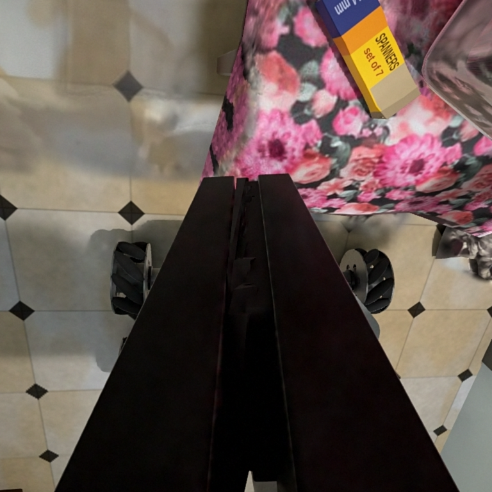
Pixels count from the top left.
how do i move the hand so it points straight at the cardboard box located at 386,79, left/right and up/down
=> About 117 mm to the right and 25 mm up.
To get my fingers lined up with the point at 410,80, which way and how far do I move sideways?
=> Estimate: 139 mm to the right.
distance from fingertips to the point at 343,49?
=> It measures 281 mm.
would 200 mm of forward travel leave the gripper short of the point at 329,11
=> Yep.
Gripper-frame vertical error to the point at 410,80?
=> Should be 24 mm up.
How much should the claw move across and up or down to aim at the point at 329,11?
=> Translate 64 mm to the right and 72 mm up.
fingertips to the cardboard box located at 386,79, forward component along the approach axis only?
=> Approximately 263 mm.
